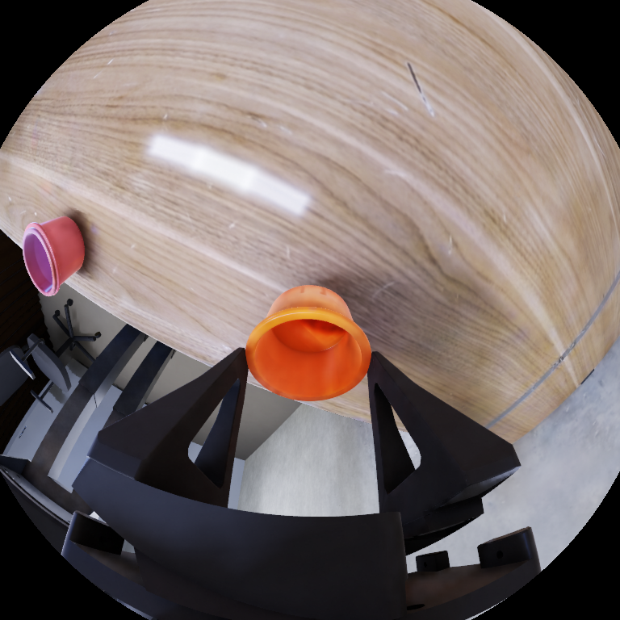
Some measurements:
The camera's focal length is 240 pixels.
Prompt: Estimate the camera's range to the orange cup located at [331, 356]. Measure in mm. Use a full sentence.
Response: In camera coordinates, the orange cup located at [331, 356] has a depth of 143 millimetres.

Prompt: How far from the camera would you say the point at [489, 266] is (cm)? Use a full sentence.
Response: From the viewpoint of this photo, the point at [489, 266] is 14.8 centimetres away.

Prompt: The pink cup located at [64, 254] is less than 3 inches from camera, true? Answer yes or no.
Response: No

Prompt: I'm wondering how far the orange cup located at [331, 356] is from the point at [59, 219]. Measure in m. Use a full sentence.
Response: The segment joining the point at [59, 219] and the orange cup located at [331, 356] has a length of 0.255 metres.

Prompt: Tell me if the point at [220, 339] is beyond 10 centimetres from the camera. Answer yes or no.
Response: Yes

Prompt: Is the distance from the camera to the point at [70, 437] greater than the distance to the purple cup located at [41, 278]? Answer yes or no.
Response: Yes

